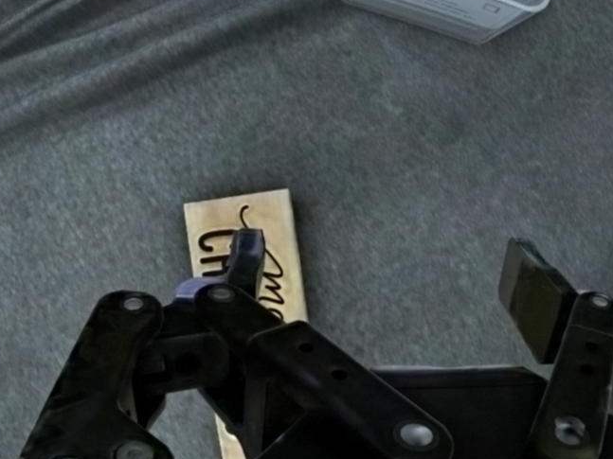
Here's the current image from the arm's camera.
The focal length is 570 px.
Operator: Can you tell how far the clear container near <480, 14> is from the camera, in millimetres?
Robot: 234
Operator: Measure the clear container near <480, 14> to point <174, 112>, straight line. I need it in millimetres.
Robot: 164
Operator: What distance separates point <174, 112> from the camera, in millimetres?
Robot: 293
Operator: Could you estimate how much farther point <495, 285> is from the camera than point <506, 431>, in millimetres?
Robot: 202
